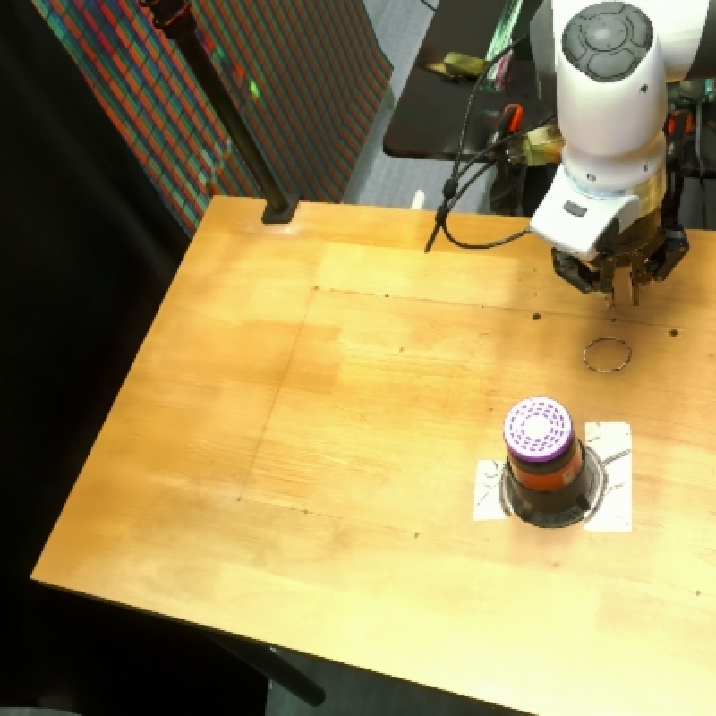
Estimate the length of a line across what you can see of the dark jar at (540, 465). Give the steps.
Physical size ≈ 6.9 cm
Edge pixels: (514, 474), (581, 454)
Size in pixels = sqrt((581 - 514)^2 + (474 - 454)^2) = 70 px
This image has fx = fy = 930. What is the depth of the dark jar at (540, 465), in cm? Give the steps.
Distance = focal length * physical size / size in pixels = 930 * 6.9 / 70 = 91.7 cm
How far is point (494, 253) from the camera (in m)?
1.186
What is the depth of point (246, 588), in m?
1.033
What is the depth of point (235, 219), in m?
1.340
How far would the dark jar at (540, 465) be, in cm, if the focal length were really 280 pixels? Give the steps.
Distance = focal length * physical size / size in pixels = 280 * 6.9 / 70 = 27.6 cm
